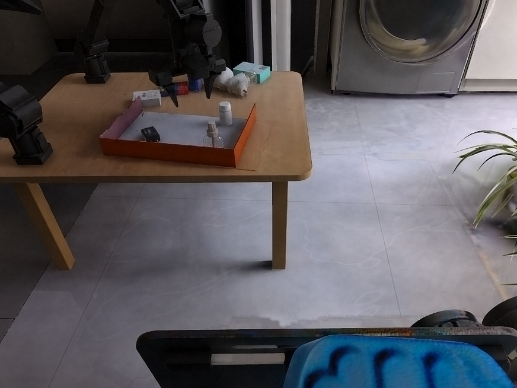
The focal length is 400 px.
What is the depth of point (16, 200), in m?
1.46
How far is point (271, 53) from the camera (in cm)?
218.9
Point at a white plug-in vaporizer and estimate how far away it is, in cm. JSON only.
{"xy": [241, 84], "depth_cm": 118.7}
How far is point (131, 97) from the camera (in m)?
1.22
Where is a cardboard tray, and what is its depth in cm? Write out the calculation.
Pixel: (126, 134)
Endpoints: (109, 126), (248, 135)
Span in pixels = sqrt((248 - 109)**2 + (135 - 126)**2) = 139 px
Real span ~ 35.4 cm
Distance from the camera = focal length * real span / span in pixels = 400 * 35.4 / 139 = 101.9 cm
